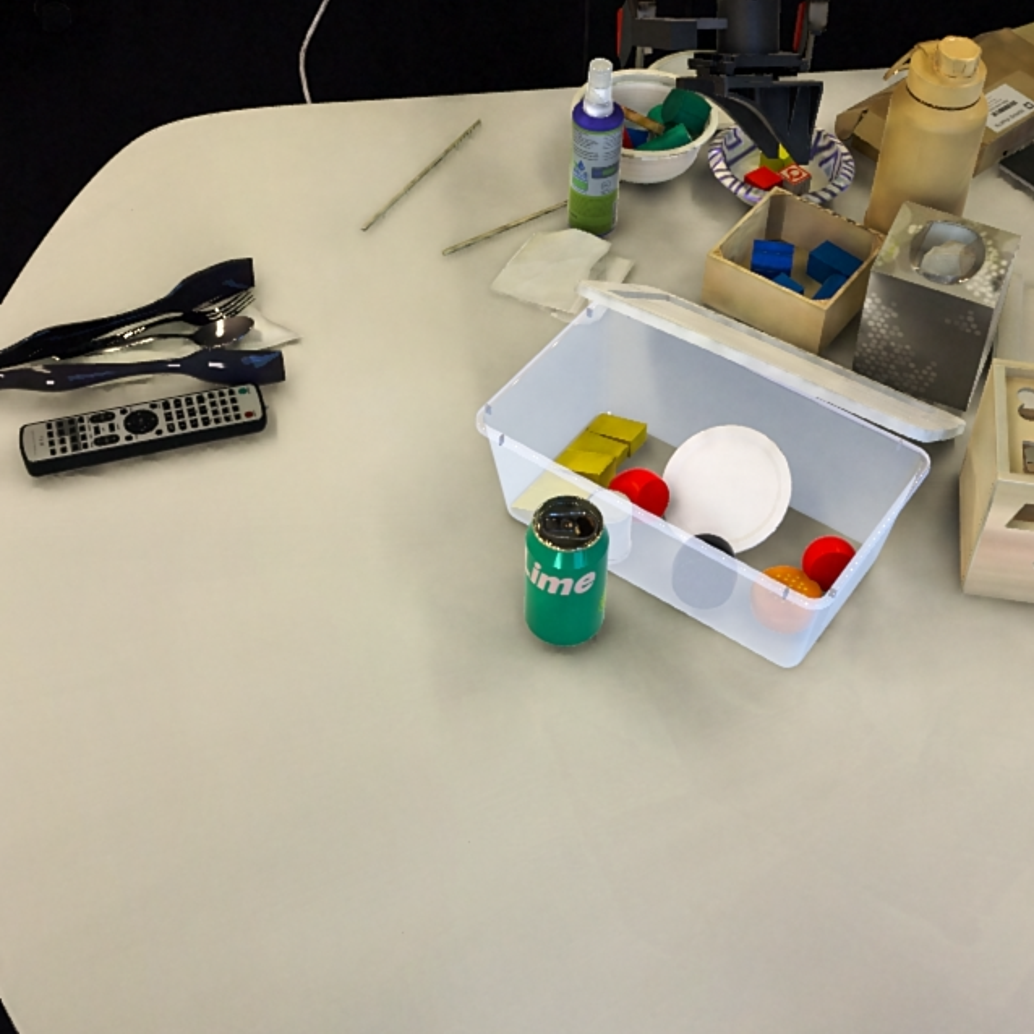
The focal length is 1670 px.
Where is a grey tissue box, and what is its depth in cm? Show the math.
Pixel: (947, 307)
Edge pixels: (906, 391), (958, 217)
Size in pixels = √((958 − 906)² + (391 − 217)²) = 182 px
Real size ≈ 16.6 cm
Distance from the camera = focal length × real size ÷ size in pixels = 1670 × 16.6 ÷ 182 = 152.3 cm
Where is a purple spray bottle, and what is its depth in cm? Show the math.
Pixel: (590, 149)
Edge pixels: (570, 162), (620, 166)
Size in pixels = √((620 − 570)² + (166 − 162)²) = 50 px
Real size ≈ 4.9 cm
Distance from the camera = focal length × real size ÷ size in pixels = 1670 × 4.9 ÷ 50 = 163.7 cm
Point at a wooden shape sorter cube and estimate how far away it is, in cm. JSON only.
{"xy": [1002, 516], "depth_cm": 131.2}
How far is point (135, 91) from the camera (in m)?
3.073
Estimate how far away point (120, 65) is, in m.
3.127
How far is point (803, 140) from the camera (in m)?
1.542
